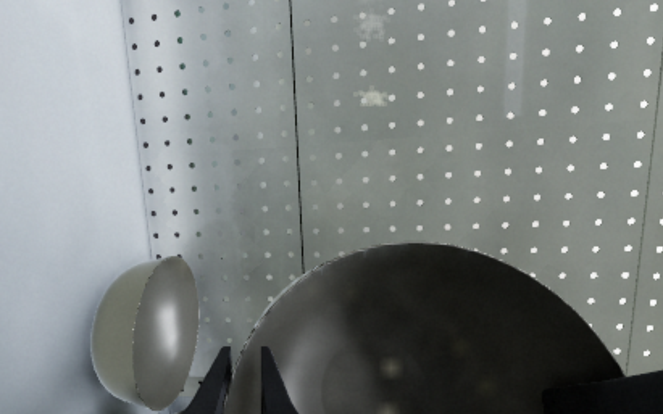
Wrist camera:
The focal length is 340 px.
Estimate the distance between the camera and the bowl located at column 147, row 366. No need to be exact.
28 centimetres
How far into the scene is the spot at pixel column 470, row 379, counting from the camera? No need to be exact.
17 centimetres
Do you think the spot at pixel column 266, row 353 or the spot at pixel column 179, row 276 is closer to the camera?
the spot at pixel column 266, row 353
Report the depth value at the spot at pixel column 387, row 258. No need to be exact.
14 centimetres
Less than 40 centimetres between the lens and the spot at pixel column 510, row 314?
yes
